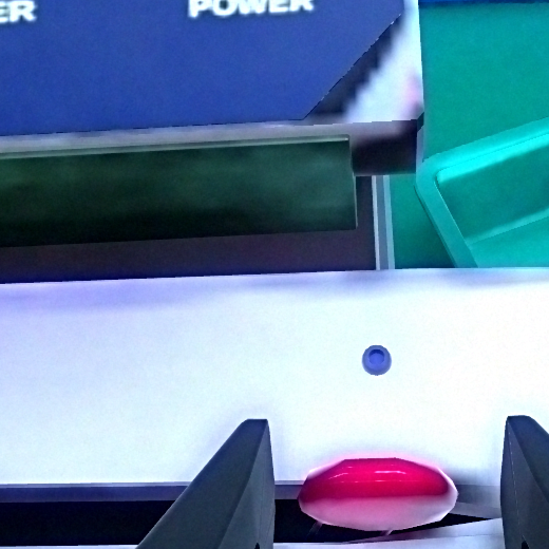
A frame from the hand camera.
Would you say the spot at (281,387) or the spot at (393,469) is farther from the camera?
The spot at (281,387)
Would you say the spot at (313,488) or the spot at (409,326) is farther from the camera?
The spot at (409,326)
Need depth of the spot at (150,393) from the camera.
128 millimetres
